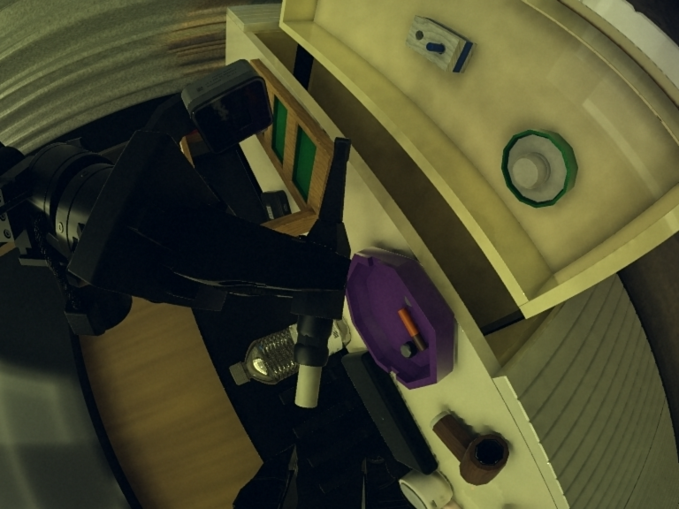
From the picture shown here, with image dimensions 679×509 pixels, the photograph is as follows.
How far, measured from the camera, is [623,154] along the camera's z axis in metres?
0.139

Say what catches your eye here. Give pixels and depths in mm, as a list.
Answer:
- black flat box (396,436): 355 mm
- smoking pipe (473,461): 188 mm
- green round container (568,152): 171 mm

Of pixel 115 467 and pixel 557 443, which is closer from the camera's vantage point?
pixel 557 443

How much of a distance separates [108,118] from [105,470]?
0.988 meters

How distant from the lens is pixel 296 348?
10.7 centimetres

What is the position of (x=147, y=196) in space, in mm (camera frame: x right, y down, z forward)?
(-57, -17, 72)

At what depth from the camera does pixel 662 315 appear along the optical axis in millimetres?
291

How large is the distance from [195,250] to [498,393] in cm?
23.6

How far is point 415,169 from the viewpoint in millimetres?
410

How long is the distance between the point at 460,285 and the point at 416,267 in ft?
0.741

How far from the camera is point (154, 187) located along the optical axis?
74mm

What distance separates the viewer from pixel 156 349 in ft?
1.516

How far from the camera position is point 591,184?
17.4 centimetres

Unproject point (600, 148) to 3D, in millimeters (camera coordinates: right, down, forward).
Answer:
(206, -84, 155)

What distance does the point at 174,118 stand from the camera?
0.138 metres

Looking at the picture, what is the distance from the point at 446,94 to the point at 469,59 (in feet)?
0.170

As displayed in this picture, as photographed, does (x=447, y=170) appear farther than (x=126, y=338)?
No

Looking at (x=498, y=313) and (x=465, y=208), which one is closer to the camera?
(x=465, y=208)
